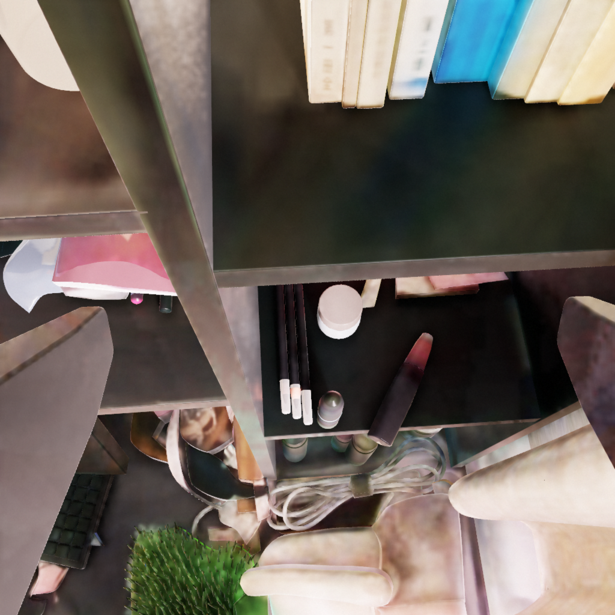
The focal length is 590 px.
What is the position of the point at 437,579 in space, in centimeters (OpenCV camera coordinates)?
(15.1, 31.6, 68.3)

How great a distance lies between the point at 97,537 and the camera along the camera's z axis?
0.789 m

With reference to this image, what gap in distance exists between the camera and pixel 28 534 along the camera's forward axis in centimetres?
8.4

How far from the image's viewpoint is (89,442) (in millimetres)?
650

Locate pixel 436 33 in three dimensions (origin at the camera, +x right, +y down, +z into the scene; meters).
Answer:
(0.046, -0.097, 0.208)

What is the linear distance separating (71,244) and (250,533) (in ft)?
1.746

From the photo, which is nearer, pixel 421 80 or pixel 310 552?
pixel 421 80

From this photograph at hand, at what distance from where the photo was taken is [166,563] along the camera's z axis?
74.3cm

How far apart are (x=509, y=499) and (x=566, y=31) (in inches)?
16.34

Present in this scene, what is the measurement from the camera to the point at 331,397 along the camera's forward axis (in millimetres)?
454

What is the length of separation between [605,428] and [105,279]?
32.8 cm

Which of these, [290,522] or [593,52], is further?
[290,522]

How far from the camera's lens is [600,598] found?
50.7 cm

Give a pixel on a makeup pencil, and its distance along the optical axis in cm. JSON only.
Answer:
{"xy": [283, 353], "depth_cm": 53.7}

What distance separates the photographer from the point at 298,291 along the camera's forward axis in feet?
1.841

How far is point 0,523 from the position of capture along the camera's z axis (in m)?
0.077

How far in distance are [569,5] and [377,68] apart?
66mm

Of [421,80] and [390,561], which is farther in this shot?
[390,561]
